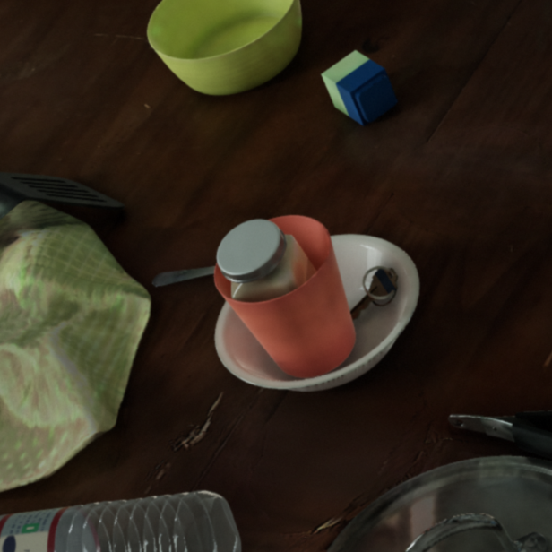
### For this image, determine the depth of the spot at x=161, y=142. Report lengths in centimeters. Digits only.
181

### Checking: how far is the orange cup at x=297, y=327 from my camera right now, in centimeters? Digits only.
151

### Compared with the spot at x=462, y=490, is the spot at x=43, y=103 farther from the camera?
Yes

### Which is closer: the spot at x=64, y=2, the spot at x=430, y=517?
spot at x=430, y=517

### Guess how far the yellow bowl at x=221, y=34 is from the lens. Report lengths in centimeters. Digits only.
188

